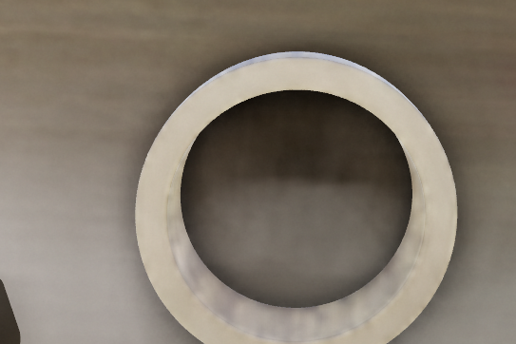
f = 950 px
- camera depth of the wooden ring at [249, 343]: 12.2 centimeters
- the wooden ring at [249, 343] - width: 4.0 centimeters
